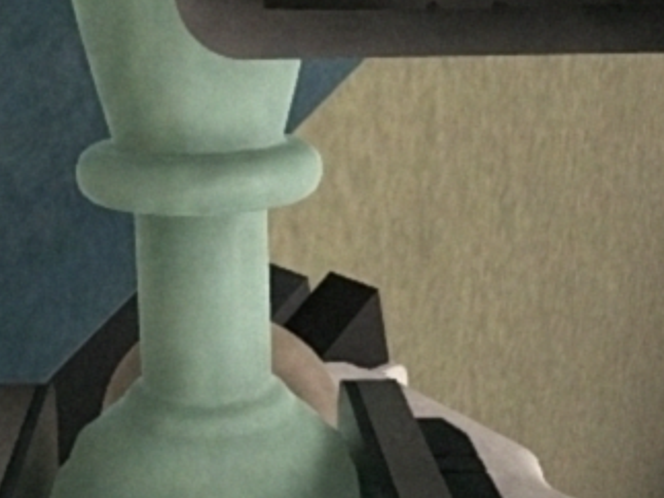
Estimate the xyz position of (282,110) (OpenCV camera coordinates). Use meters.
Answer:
(-0.005, -0.015, 0.132)

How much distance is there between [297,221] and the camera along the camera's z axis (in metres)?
1.95

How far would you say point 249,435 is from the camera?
0.13m

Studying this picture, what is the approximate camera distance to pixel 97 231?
408 mm

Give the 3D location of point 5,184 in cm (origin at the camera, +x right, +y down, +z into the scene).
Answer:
(-9.7, -1.9, 36.4)

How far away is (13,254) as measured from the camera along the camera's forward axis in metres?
0.38

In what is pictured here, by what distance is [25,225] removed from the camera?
0.38m

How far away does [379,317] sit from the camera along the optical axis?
21.77 inches

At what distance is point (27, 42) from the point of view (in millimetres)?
355

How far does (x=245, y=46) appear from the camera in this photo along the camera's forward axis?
0.09 meters

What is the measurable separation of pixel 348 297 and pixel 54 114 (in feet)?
0.66

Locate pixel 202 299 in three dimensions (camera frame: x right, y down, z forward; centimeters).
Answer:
(-1.4, 0.5, 13.3)

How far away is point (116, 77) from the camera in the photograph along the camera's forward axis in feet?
0.41
